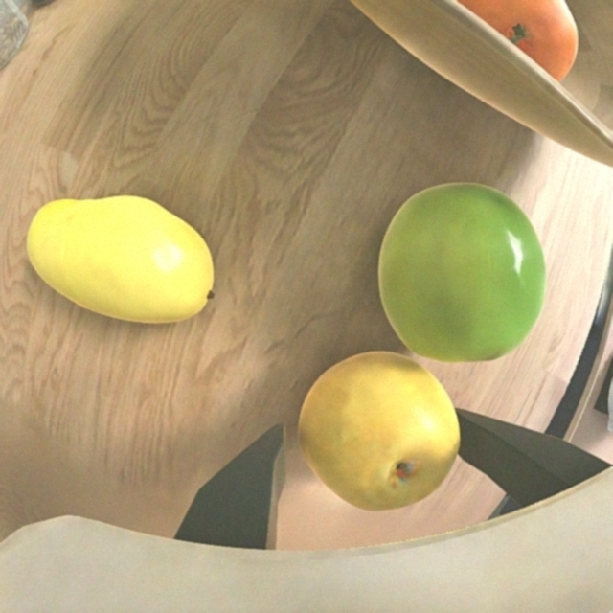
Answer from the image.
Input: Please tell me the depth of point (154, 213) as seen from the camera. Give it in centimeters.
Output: Approx. 12.6 cm
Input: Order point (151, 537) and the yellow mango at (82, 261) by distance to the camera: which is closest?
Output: Point (151, 537)
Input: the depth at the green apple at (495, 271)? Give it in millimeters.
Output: Approx. 96 mm
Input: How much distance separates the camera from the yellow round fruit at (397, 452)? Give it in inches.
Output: Approx. 4.2 in
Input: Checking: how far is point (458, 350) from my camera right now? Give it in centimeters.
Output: Approx. 11.0 cm
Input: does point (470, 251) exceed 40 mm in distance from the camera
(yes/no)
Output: Yes
